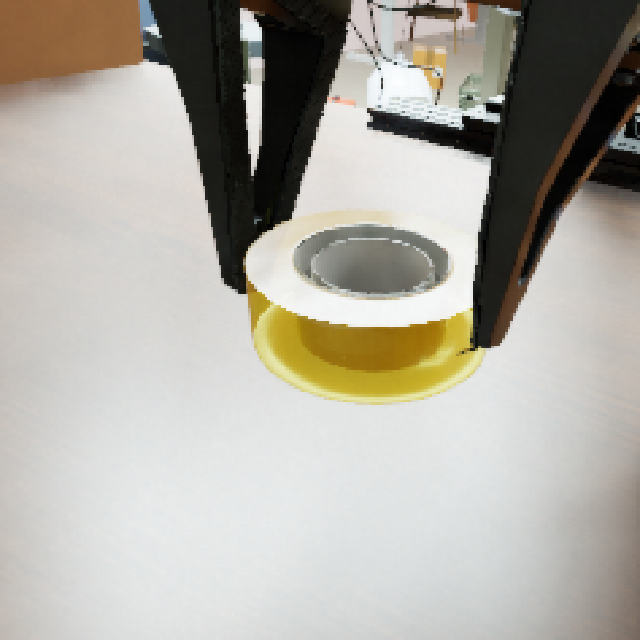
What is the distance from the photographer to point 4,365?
367mm

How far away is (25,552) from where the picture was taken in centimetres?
26.0

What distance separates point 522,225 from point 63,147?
0.605 meters

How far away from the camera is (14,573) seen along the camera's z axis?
251 millimetres

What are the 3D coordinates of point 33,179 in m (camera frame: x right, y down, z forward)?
(-0.204, -0.097, 0.601)

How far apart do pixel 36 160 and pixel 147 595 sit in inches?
18.84

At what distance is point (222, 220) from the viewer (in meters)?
0.166

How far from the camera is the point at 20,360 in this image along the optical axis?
0.372 meters

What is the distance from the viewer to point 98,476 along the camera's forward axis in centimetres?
29.5

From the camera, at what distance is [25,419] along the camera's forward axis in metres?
0.329

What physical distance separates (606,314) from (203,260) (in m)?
0.243

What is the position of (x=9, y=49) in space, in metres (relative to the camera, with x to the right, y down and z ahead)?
(-0.307, -0.266, 0.857)

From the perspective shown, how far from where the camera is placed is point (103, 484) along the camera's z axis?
0.291 meters

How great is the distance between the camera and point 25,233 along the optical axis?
0.509 m

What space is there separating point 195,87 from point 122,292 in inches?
11.54

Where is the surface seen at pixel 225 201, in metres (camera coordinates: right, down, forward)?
(-0.018, -0.023, 0.164)
